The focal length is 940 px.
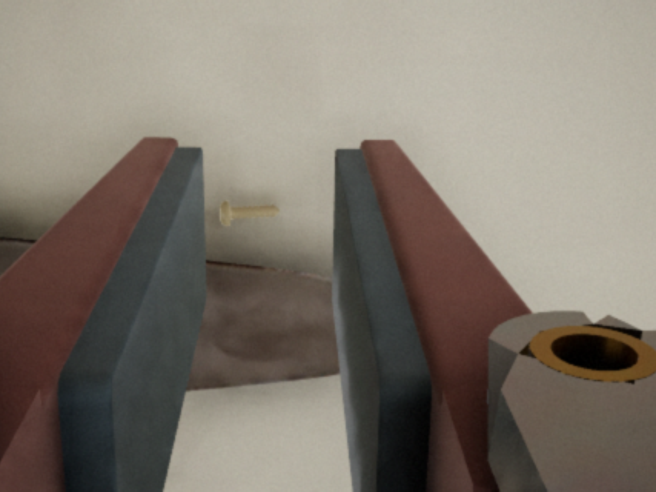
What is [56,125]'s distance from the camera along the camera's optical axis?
0.484 feet

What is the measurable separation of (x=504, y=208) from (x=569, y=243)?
0.49 inches

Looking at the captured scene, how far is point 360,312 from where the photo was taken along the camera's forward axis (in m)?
0.07

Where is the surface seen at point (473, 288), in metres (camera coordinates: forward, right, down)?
(0.065, 0.010, 0.003)

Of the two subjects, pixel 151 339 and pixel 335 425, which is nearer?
pixel 151 339

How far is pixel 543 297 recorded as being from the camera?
15.6 cm

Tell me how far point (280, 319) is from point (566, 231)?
4.9 centimetres

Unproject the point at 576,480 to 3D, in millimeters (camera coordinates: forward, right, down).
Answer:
(34, 9, 9)

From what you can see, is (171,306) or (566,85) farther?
(566,85)

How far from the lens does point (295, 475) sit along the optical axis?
0.524 feet

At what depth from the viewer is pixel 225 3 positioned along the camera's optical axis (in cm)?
14.6

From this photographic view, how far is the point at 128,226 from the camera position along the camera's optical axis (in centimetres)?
7.8

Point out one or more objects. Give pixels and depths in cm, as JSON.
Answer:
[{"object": "small screw", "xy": [248, 211], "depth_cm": 14.8}]

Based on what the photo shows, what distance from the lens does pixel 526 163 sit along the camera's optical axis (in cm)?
15.2

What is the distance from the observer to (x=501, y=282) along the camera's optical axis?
0.07 m

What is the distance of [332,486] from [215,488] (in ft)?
0.07

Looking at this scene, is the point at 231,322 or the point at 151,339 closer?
the point at 151,339
